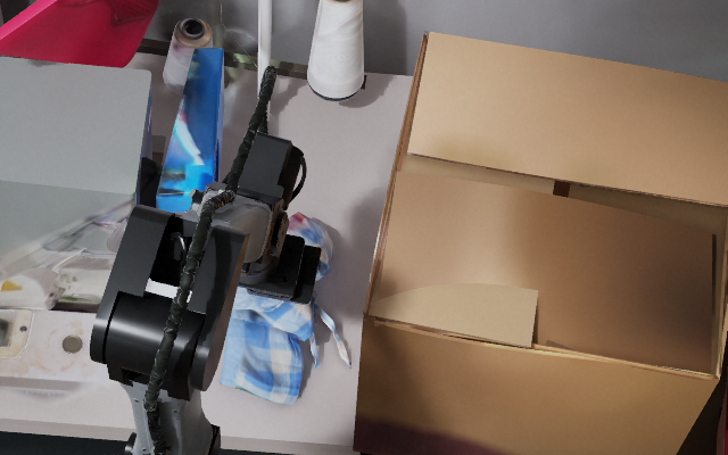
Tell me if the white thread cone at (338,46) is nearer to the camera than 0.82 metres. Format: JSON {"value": false}
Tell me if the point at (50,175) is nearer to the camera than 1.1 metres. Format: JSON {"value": false}
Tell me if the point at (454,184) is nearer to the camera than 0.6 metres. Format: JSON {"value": false}
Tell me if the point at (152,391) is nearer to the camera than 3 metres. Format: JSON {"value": true}
